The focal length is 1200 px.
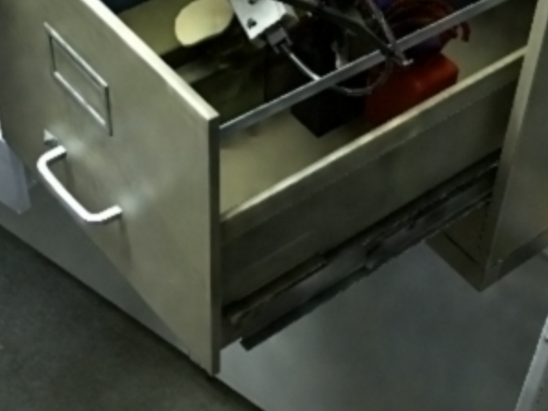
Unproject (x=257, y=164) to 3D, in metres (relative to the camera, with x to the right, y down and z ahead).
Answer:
(-0.016, -0.039, 1.171)

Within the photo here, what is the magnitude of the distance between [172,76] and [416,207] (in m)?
0.33

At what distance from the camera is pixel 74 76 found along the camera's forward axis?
3.141 feet

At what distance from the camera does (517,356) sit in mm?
1505

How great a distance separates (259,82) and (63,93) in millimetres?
236

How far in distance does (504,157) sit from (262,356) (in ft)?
3.03

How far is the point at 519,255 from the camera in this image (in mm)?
1250

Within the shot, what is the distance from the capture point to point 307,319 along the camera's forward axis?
178.8cm

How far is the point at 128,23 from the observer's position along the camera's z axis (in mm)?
1112

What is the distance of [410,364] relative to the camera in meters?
1.68

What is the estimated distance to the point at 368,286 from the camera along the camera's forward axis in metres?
1.63

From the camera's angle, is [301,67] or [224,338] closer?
[301,67]

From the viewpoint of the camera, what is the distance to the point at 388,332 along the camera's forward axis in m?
1.67

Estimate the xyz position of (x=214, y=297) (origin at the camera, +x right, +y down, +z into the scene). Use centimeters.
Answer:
(-4.5, 7.2, 94.2)

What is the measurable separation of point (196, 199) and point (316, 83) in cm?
12.4

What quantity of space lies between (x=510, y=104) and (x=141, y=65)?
0.39 m

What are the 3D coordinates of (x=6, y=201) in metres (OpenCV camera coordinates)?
(-0.328, -0.005, 1.512)

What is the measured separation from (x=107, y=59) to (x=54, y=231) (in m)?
1.33

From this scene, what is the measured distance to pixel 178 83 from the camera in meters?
0.82
